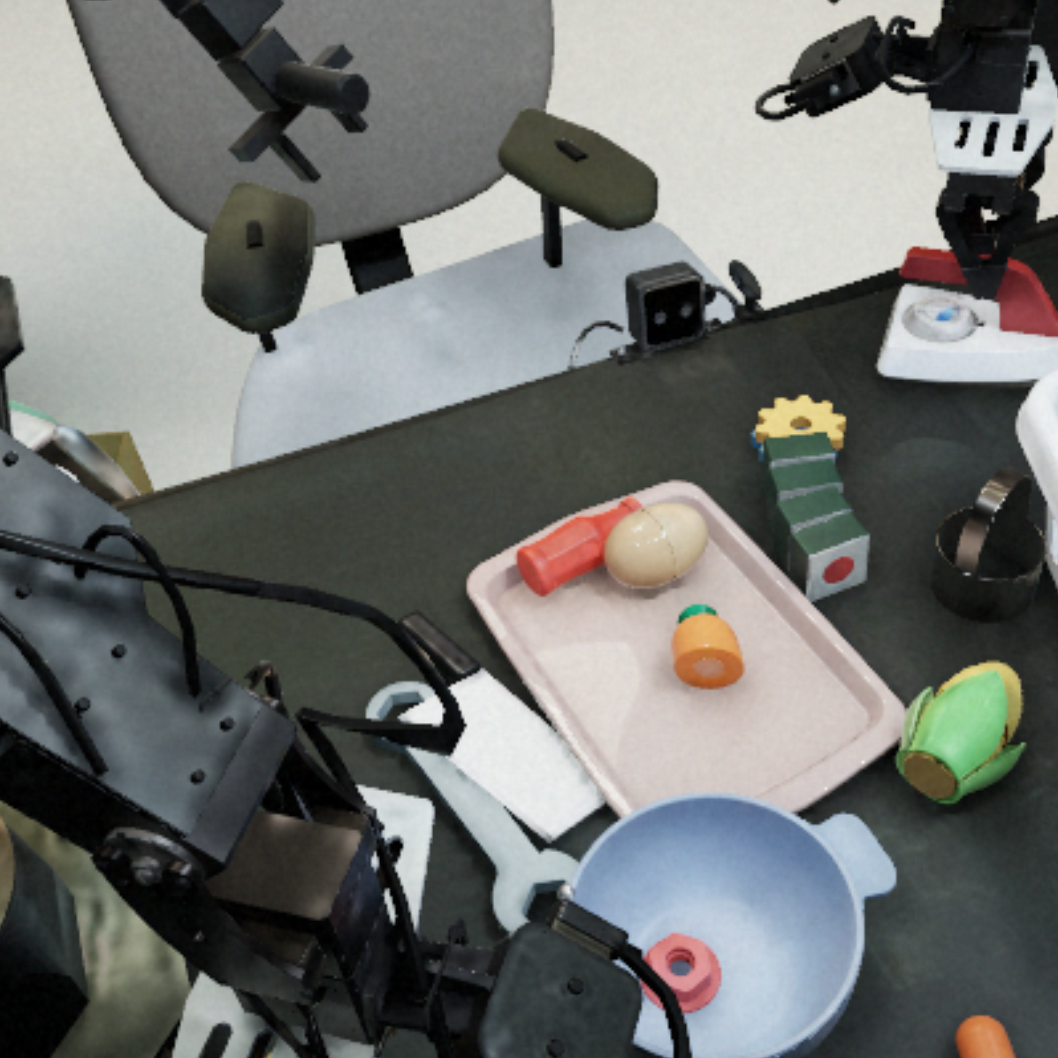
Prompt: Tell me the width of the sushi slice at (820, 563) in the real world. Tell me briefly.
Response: Best guess: 4.5 cm.

